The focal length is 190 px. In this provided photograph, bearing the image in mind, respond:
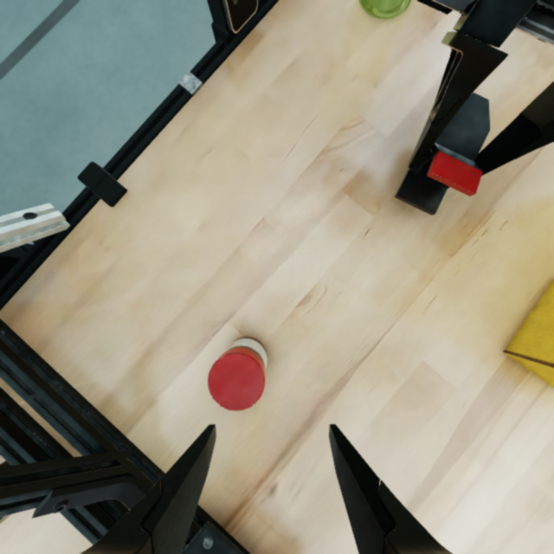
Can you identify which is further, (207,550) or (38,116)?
(38,116)

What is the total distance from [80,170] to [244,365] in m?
1.591

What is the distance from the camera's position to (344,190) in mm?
205

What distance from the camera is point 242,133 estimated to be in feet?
0.686

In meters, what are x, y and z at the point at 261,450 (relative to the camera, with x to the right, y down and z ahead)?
(-0.016, 0.183, 0.196)

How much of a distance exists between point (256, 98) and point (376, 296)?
259 millimetres

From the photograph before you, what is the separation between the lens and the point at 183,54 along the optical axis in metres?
1.087

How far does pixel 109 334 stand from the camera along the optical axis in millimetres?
202

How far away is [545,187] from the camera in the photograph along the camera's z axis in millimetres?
204

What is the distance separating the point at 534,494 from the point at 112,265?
1.664 ft

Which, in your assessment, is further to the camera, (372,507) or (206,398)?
(206,398)

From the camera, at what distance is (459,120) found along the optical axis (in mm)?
156

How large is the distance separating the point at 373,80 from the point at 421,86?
0.177ft

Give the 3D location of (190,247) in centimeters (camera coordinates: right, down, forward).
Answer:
(-9.5, -3.3, 20.5)

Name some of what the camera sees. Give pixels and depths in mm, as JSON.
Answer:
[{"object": "jar", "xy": [248, 364], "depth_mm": 148}]

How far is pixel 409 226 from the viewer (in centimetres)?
20.3

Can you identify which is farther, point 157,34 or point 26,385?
point 157,34

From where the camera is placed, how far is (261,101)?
210mm
